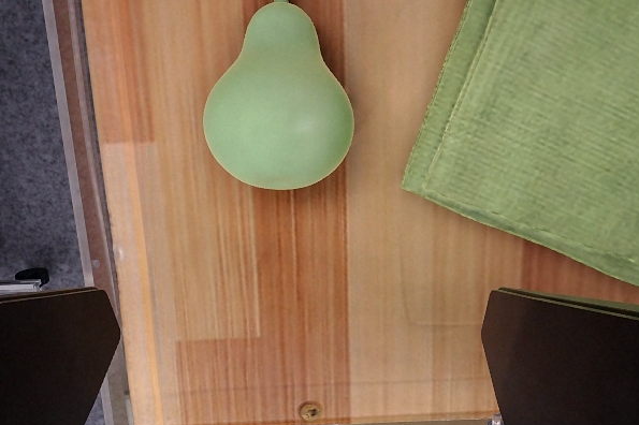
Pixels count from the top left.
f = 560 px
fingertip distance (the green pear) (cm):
6
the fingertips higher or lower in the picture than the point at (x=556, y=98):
lower
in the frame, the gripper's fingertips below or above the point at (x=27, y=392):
above
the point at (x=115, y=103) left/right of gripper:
left
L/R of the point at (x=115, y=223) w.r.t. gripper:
left
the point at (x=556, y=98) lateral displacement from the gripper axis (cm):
right 7
